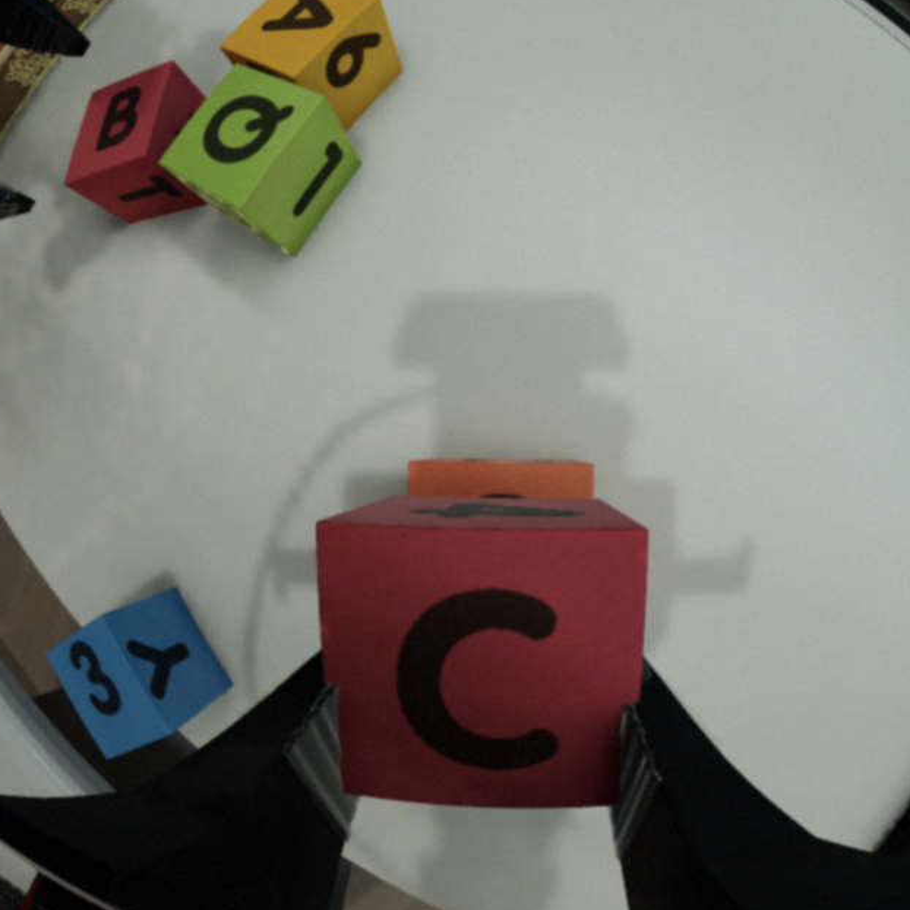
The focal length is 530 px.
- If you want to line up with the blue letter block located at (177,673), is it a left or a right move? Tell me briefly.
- My answer: left.
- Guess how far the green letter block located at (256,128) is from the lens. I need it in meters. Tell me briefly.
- 0.152 metres, roughly.
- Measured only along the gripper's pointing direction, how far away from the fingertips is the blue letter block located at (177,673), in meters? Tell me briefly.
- 0.026 metres more.
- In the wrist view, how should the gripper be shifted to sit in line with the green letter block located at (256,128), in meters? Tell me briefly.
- Shift it 0.087 metres left and 0.111 metres up.
